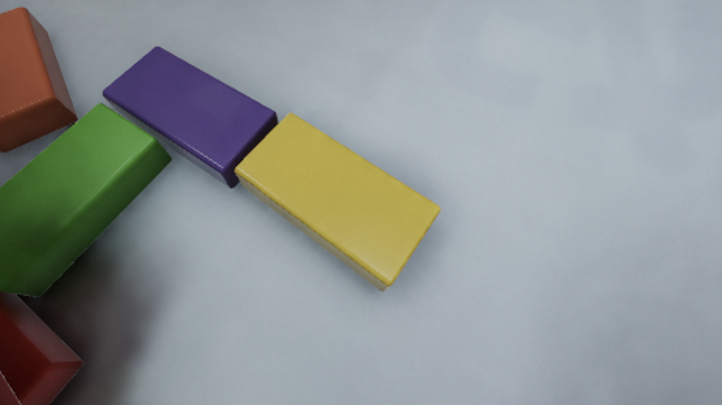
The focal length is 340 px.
Where along the depth axis is the orange short block near column 3, row 77, counting from the camera?
That's 109 mm.
how far away is the green short block near column 83, row 195 from the camera in this shot
The camera is 96 mm from the green short block near column 83, row 195.
Where along the depth axis is the pale yellow short block near column 292, row 173, counting from the camera?
Somewhere near 107 mm.
I need to know: is the spot at pixel column 364, row 298 nearer the camera than the spot at pixel column 488, row 39 is?
Yes
